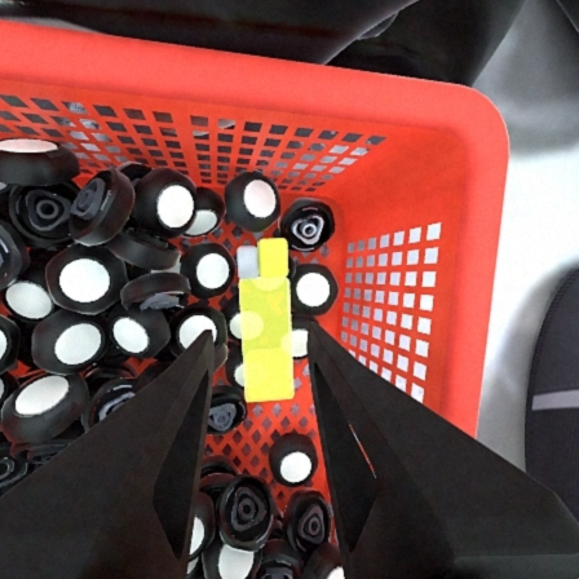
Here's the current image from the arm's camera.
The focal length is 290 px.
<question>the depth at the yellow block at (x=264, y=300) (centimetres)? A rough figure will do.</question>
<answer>Roughly 14 centimetres.</answer>
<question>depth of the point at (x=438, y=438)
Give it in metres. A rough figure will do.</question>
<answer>It's 0.06 metres away.</answer>
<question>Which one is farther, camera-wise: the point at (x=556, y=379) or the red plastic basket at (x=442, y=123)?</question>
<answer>Probably the point at (x=556, y=379).</answer>
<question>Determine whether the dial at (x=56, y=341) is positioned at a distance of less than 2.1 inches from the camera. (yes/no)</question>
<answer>No.</answer>
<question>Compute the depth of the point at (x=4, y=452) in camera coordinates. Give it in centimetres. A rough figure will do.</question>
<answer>Maybe 12 centimetres.</answer>
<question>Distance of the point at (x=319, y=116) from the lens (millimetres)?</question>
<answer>I'd estimate 90 millimetres.</answer>
